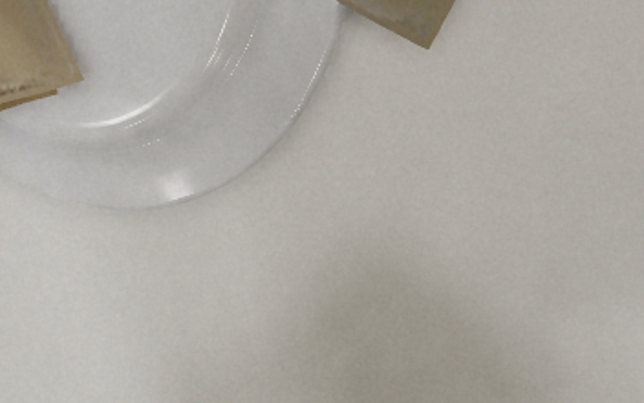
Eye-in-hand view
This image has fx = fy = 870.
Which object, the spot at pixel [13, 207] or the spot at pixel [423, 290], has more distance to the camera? Comparing the spot at pixel [423, 290] and the spot at pixel [13, 207], the more distant object is the spot at pixel [13, 207].
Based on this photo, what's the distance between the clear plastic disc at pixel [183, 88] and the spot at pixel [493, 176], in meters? Going straight from the clear plastic disc at pixel [183, 88] to the spot at pixel [493, 176] covers 0.094 m.
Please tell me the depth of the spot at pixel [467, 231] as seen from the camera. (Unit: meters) The camera sees the spot at pixel [467, 231] at a depth of 0.253 m.
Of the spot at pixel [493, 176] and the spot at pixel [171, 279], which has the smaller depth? The spot at pixel [493, 176] and the spot at pixel [171, 279] differ in depth, and the closer of them is the spot at pixel [493, 176].
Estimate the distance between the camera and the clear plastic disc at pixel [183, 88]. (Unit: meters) Relative to the camera, the clear plastic disc at pixel [183, 88] sits at a depth of 0.261 m.
